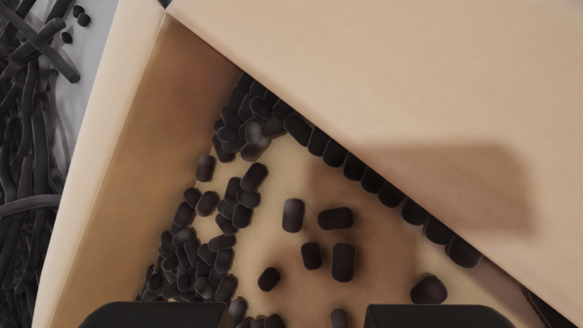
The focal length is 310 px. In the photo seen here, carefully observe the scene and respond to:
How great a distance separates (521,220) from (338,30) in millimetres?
117

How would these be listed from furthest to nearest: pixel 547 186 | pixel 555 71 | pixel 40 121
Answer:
pixel 40 121 → pixel 555 71 → pixel 547 186

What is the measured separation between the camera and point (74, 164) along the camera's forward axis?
0.34m

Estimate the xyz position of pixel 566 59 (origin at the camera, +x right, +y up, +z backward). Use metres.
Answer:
(0.121, 0.046, -0.139)

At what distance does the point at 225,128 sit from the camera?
26.3cm

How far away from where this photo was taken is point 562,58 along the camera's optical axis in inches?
5.48

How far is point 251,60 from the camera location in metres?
0.16

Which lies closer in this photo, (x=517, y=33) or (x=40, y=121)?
(x=517, y=33)

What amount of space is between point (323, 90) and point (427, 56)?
0.05m

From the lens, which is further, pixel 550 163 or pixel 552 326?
pixel 552 326

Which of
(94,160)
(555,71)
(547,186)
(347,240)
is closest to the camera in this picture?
(547,186)

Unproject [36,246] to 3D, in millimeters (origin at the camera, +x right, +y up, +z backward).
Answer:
(-428, -138, -529)

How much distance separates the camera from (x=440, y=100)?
0.13 m

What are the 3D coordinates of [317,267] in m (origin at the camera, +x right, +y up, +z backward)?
(0.020, -0.076, -0.232)

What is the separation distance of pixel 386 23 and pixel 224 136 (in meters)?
0.15

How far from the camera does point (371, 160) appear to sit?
0.405ft

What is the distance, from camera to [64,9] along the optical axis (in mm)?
542

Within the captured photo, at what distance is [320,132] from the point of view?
8.76 inches

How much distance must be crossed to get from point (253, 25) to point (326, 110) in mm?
71

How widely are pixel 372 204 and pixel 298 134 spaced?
73mm

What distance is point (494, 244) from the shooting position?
10.2cm

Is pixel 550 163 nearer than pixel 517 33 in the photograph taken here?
Yes

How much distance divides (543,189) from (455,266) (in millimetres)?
102
